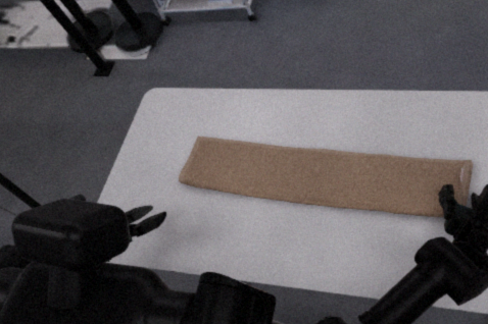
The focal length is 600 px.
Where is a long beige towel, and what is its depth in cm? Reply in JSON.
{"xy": [299, 167], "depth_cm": 161.3}
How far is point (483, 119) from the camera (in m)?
1.54
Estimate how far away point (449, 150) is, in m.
1.52
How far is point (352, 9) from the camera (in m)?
3.01
